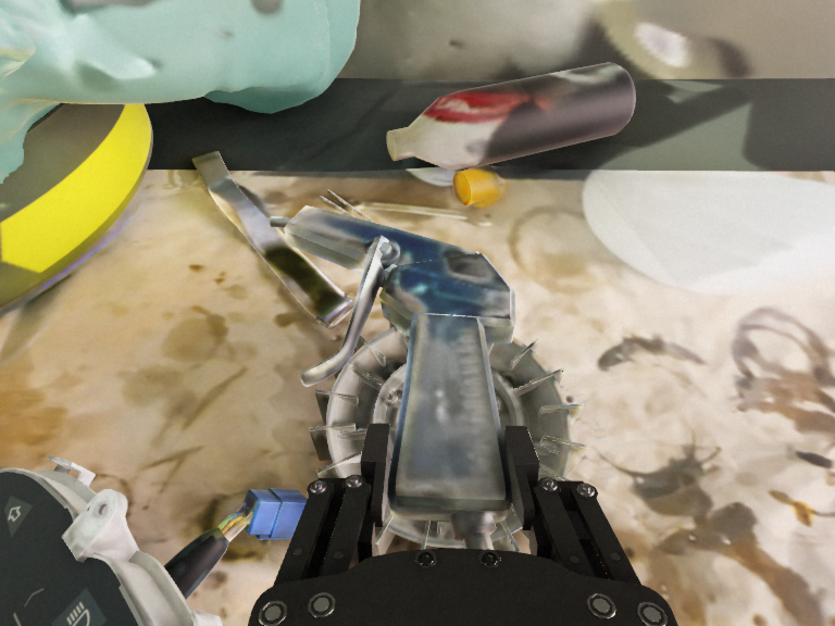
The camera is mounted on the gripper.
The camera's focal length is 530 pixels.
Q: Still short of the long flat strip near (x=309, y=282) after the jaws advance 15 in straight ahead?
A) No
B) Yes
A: A) No
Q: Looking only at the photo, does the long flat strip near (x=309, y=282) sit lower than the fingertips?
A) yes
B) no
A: B) no
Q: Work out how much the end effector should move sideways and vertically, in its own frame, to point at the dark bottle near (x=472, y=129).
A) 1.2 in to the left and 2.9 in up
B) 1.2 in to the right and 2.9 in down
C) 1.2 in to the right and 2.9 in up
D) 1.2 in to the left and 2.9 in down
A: C) 1.2 in to the right and 2.9 in up
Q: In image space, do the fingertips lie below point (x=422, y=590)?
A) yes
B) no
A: B) no
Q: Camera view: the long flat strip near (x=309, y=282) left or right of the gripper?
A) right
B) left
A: B) left
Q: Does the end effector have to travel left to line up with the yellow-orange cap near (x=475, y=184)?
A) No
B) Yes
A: A) No
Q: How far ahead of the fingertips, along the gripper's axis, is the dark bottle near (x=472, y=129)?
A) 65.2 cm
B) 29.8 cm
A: B) 29.8 cm
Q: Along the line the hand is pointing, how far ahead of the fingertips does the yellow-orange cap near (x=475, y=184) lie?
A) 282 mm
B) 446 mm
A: A) 282 mm
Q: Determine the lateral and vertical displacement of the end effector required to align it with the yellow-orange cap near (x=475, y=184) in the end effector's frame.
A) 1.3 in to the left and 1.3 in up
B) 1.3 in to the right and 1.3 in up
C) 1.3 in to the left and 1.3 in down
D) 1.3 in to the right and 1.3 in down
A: B) 1.3 in to the right and 1.3 in up
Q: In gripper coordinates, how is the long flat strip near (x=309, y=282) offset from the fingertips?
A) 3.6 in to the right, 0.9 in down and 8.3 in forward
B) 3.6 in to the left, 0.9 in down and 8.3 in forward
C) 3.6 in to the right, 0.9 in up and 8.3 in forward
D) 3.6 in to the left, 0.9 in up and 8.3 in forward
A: B) 3.6 in to the left, 0.9 in down and 8.3 in forward
